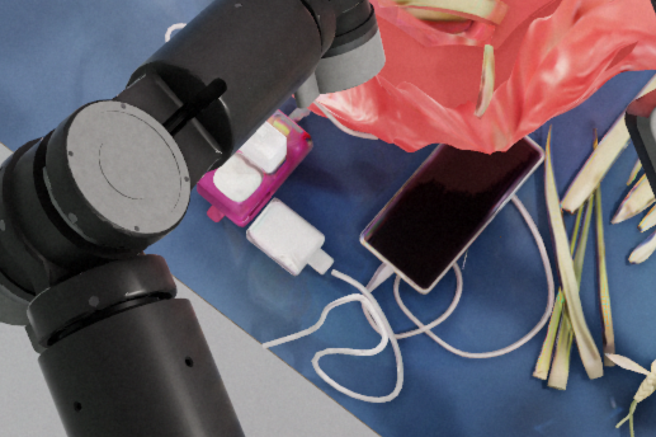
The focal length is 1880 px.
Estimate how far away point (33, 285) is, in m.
1.164
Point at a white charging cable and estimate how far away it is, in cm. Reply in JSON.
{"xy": [539, 240], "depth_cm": 165.6}
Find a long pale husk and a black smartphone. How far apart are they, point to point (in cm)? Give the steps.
Long pale husk: at (586, 342), depth ≈ 163.5 cm
Black smartphone: at (449, 198), depth ≈ 164.8 cm
Difference across the image ≈ 17.3 cm
Depth difference = 164.8 - 163.5 = 1.3 cm
Straight-line distance = √(difference across the image² + depth difference²) = √(17.3² + 1.3²) = 17.3 cm
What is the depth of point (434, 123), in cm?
156.2
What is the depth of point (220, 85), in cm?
119.4
